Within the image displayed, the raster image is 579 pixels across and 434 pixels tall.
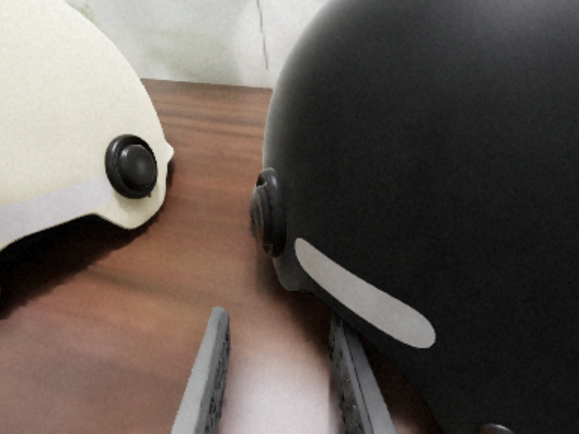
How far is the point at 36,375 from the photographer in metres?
0.118

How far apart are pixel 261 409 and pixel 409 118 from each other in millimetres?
115

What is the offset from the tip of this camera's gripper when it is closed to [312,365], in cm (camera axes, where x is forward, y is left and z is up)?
(0.1, -1.4, -1.6)

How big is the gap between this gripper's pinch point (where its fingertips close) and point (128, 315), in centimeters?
7.7

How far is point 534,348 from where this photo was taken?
7.7cm

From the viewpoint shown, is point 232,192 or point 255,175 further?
point 255,175

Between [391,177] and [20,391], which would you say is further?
[20,391]

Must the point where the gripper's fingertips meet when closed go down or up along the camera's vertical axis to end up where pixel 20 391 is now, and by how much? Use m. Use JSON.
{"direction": "down", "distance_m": 0.022}

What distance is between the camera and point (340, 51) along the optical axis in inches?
3.72

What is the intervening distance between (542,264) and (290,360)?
9.8cm

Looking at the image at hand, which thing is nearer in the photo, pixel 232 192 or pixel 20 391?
pixel 20 391

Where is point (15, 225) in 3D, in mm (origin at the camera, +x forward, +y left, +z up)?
(127, 126, -4)

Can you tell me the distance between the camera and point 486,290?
0.077 meters

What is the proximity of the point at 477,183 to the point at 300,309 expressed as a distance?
0.104 meters

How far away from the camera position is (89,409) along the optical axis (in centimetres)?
11.0

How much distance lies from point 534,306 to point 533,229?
0.020 meters

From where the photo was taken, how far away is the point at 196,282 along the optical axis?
160 mm

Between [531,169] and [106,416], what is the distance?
0.510ft

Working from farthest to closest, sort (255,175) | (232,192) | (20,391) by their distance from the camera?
(255,175) → (232,192) → (20,391)

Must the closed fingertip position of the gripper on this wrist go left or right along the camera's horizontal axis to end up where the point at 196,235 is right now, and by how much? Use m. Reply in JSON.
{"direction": "left", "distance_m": 0.057}

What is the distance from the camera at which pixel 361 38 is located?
89 millimetres

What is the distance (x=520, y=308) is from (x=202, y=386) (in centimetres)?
9.0

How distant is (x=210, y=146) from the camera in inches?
11.57

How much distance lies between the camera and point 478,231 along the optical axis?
0.073 m

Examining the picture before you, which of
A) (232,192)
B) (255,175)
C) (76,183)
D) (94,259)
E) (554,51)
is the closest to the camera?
(554,51)

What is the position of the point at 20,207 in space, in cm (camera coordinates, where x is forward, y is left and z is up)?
(12.6, 12.3, 0.5)

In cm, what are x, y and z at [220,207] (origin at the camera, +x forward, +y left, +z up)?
(21.5, 5.2, 0.7)
